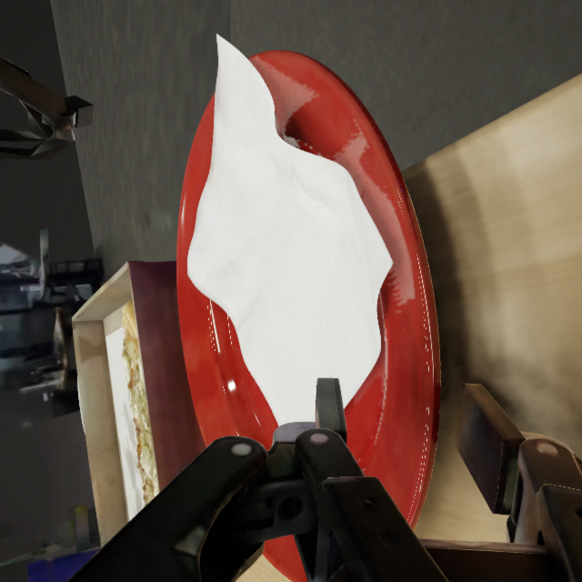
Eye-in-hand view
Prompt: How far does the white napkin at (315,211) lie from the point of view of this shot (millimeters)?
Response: roughly 231 millimeters

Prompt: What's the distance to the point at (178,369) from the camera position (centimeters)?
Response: roughly 42.2 centimeters

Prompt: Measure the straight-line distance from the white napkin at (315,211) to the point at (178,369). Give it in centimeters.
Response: roughly 24.2 centimeters

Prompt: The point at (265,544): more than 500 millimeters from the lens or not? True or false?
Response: false

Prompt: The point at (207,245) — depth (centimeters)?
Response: roughly 33.7 centimeters

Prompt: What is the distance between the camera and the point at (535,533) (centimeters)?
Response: roughly 9.9 centimeters

